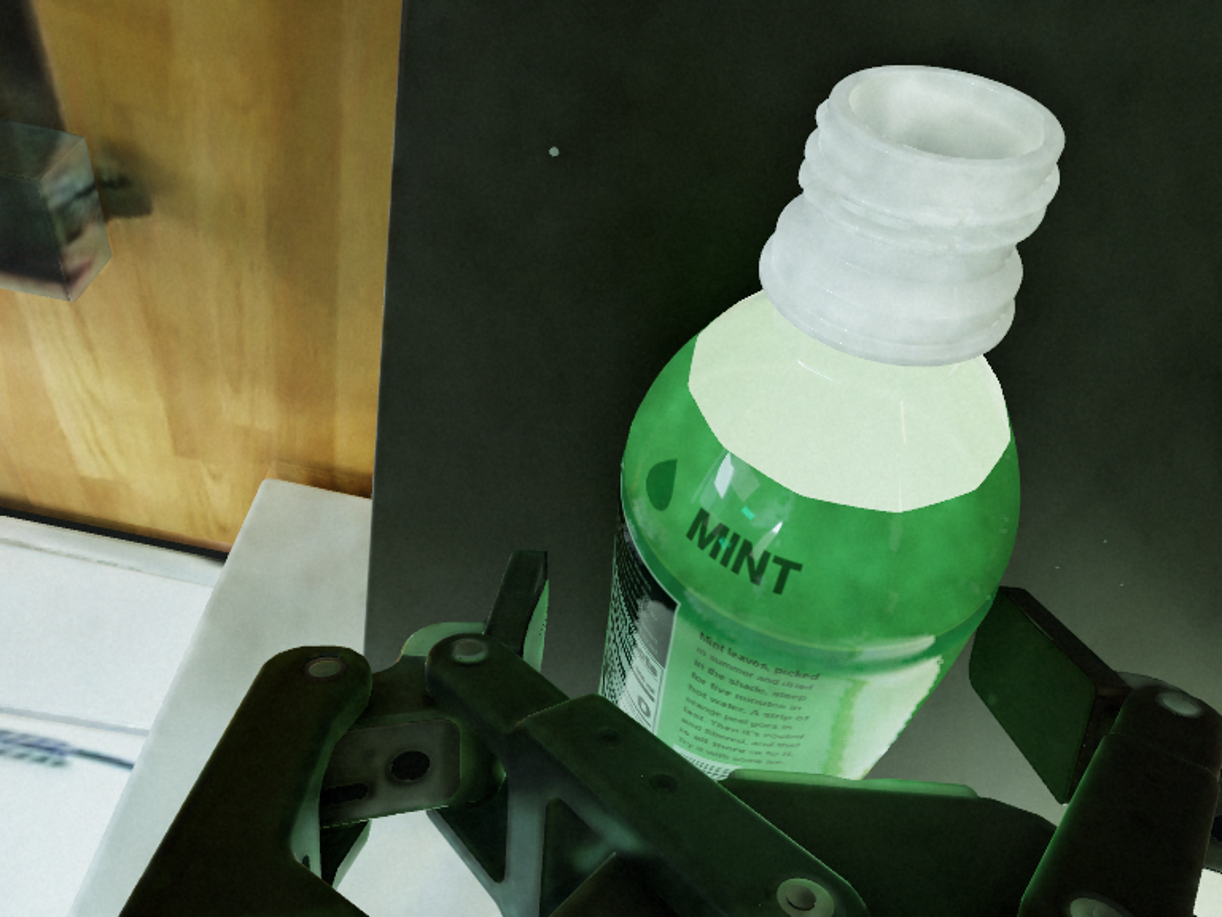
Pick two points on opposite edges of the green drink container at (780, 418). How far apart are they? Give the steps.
Actual size ≈ 5.4 cm
Edges: (641, 401), (1016, 447)
Size in the image = √((1016 - 641)² + (447 - 401)²) = 378 px
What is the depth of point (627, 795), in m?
0.079
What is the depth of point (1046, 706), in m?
0.132
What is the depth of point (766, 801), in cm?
9.0
